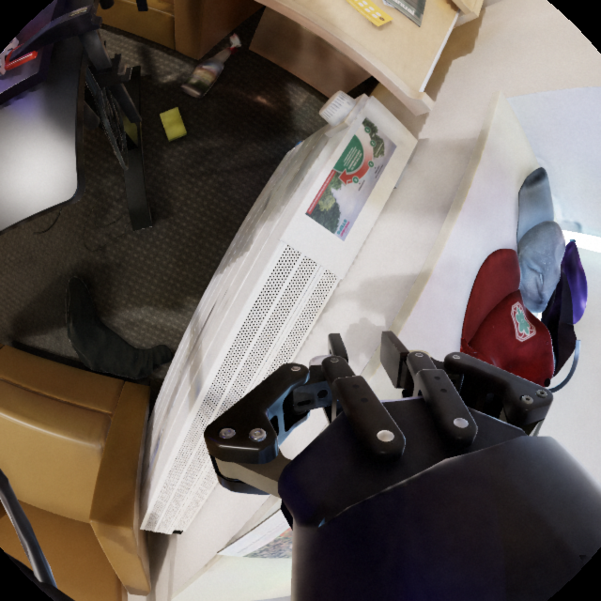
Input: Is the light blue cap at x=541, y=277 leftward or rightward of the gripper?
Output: It's right for the light blue cap at x=541, y=277.
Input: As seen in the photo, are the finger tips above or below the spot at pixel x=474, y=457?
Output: The finger tips appear above the spot at pixel x=474, y=457 in the photo.
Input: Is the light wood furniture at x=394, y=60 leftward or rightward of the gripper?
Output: It's right for the light wood furniture at x=394, y=60.
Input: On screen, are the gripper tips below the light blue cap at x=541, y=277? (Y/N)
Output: Y.
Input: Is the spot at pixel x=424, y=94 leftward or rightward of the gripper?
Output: It's right for the spot at pixel x=424, y=94.
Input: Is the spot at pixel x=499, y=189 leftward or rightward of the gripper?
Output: It's right for the spot at pixel x=499, y=189.
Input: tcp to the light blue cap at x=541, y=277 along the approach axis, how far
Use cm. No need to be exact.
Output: 15 cm more.
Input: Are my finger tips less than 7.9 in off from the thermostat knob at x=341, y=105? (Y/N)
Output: N
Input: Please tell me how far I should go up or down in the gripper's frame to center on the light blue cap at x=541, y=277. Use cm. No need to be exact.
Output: You'd move 3 cm up.
